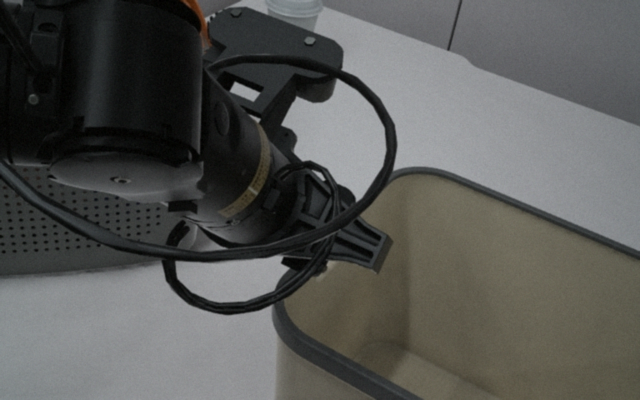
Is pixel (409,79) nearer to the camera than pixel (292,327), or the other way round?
Pixel (292,327) is nearer.
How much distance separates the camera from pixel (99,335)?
I'd estimate 0.73 meters.
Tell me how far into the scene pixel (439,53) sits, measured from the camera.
Depth: 1.35 meters.
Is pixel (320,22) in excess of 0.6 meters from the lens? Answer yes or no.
yes
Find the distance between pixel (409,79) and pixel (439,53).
Around 0.13 meters, point to point.
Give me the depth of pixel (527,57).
Close to 1.37 meters.
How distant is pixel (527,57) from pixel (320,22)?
Looks like 0.39 meters.
